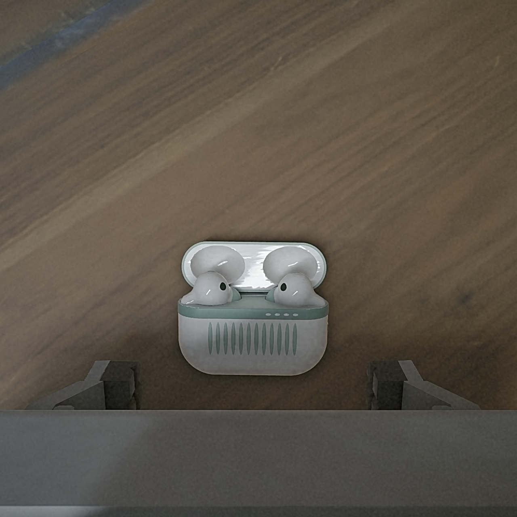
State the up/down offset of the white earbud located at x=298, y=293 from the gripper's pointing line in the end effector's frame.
2.1 cm up
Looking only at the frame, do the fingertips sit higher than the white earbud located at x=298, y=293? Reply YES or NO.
NO
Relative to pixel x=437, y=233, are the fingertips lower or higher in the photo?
Lower
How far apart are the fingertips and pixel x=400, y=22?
Roughly 19.2 cm
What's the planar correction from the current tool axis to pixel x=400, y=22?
7.2 cm right, 12.8 cm up
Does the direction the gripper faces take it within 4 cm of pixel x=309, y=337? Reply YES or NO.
YES
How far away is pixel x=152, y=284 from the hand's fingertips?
Roughly 7.5 cm
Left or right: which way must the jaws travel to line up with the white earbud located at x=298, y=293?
Right
